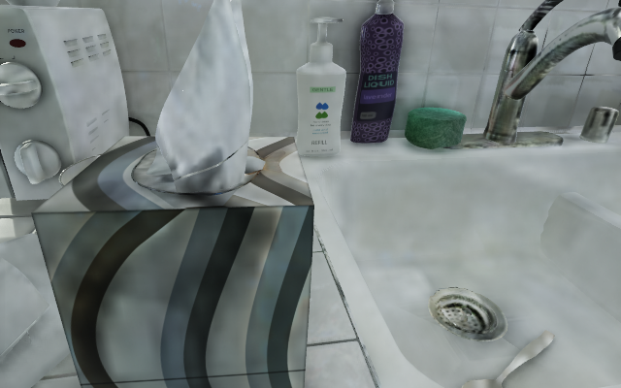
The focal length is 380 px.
Between the metal spoon at column 537, row 344 and the spot at column 46, row 128, the one lying at greater depth is the metal spoon at column 537, row 344.
Going straight from the green sponge at column 437, row 126 to the spot at column 46, row 128 covers 53.8 cm.
The camera sees the white crumpled sheet at column 189, row 125 at a depth of 15.4 cm.
Between the soap dispenser bottle at column 325, row 138 and the spot at column 308, row 373, the one more in the foreground is the spot at column 308, row 373.
The range from the camera to the purple soap bottle at column 377, row 79 is 63.6 cm.
In this image, the depth of the green sponge at column 437, row 126 is roughly 63.5 cm.
By my estimate, the spot at column 69, row 78 is 39.3 cm from the camera.
Weighing the spot at column 47, row 331 against the spot at column 36, row 226 for camera distance, the nearer is the spot at column 36, row 226.
